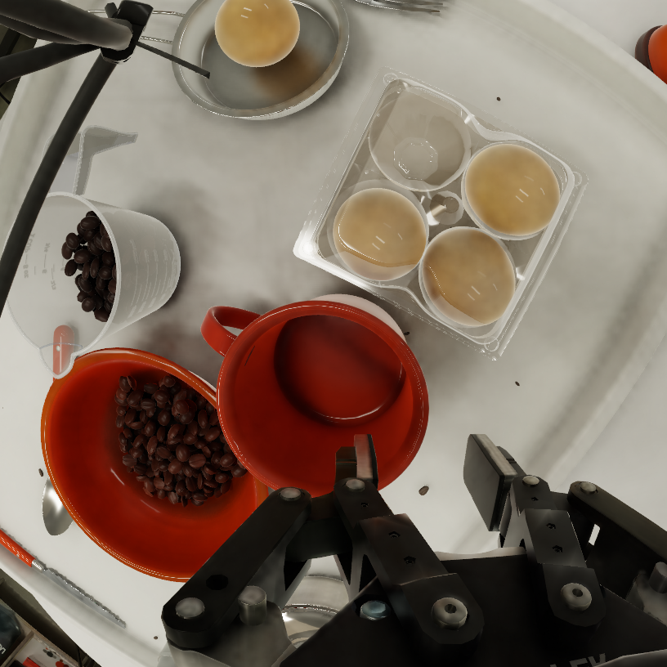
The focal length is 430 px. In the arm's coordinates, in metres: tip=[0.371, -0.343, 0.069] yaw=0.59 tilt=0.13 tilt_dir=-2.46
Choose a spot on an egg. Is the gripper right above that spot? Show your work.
Egg: pixel (245, 42)
Where the gripper would land: (417, 448)
Error right in the picture ≈ -0.076 m
Error up in the picture ≈ 0.185 m
Picture right, in the arm's axes = (cos(yaw), sin(yaw)) = (cos(0.59), sin(0.59)) = (0.831, 0.556)
Picture up, in the arm's axes = (-sin(yaw), cos(yaw)) = (-0.556, 0.831)
Move = error right × picture right + error up × picture up = -0.076 × (0.831, 0.556) + 0.185 × (-0.556, 0.831) = (-0.166, 0.111) m
Target = tip + move = (0.371, -0.343) + (-0.166, 0.111) = (0.205, -0.232) m
Length of the move = √((-0.166)² + 0.111²) = 0.200 m
Lined up (within 0.02 m)? 0.200 ≥ 0.02, so no
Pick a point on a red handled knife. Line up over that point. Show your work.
Red handled knife: pixel (28, 557)
Where the gripper would land: (417, 448)
Error right in the picture ≈ -0.375 m
Error up in the picture ≈ -0.215 m
Picture right, in the arm's axes = (cos(yaw), sin(yaw)) = (cos(0.59), sin(0.59)) = (0.831, 0.556)
Picture up, in the arm's axes = (-sin(yaw), cos(yaw)) = (-0.556, 0.831)
Move = error right × picture right + error up × picture up = -0.375 × (0.831, 0.556) + (-0.215) × (-0.556, 0.831) = (-0.192, -0.387) m
Target = tip + move = (0.371, -0.343) + (-0.192, -0.387) = (0.179, -0.730) m
Length of the move = √((-0.192)² + (-0.387)²) = 0.432 m
Lined up before moving (within 0.02 m)? 0.432 ≥ 0.02, so no
